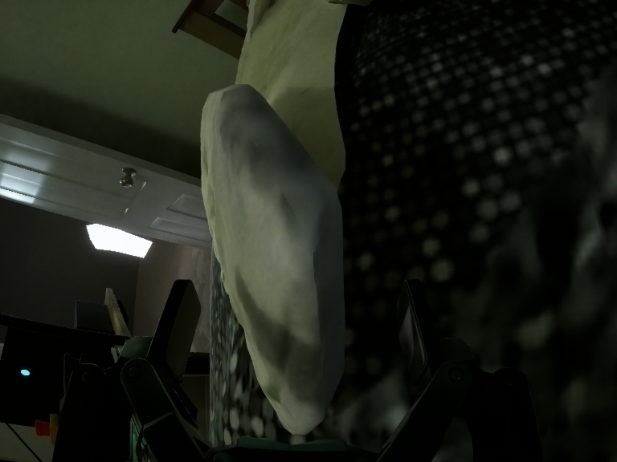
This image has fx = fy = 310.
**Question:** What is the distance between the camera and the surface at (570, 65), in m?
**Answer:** 0.137 metres

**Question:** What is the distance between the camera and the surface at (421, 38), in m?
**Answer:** 0.230 metres

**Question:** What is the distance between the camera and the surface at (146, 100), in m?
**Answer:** 1.076 metres

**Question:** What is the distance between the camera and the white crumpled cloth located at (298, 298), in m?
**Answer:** 0.096 metres

